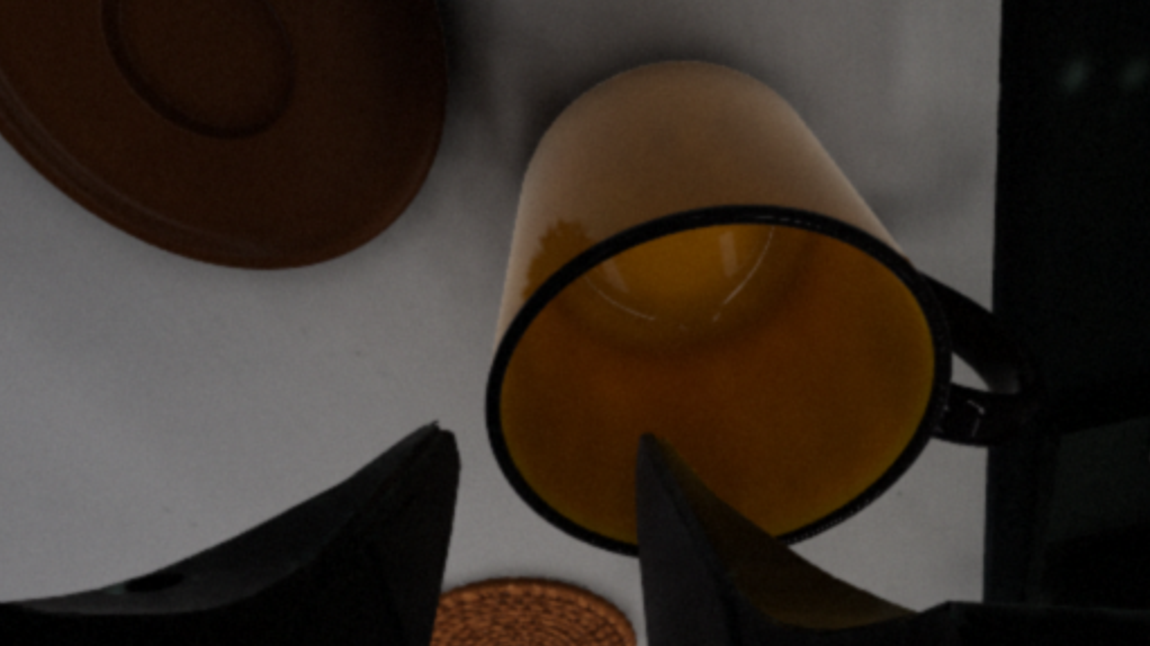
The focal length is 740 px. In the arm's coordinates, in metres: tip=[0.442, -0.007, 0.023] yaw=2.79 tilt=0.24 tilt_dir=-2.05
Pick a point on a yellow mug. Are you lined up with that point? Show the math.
Yellow mug: at (703, 334)
Going straight down, the gripper lands at: (550, 223)
Gap right in the picture: about 0.046 m
Gap up in the picture: about -0.034 m
Picture right, in the arm's axes = (cos(yaw), sin(yaw)) = (cos(2.79), sin(2.79)) = (-0.939, 0.344)
Picture up, in the arm's axes = (-sin(yaw), cos(yaw)) = (-0.344, -0.939)
Move = gap right * picture right + gap up * picture up = 0.046 * (-0.939, 0.344) + (-0.034) * (-0.344, -0.939) = (-0.031, 0.048) m
New position = tip + move = (0.442, -0.007) + (-0.031, 0.048) = (0.411, 0.041) m
Distance to move = sqrt((-0.031)^2 + 0.048^2) = 0.057 m
Lined up (within 0.02 m)? 0.057 >= 0.02, so no
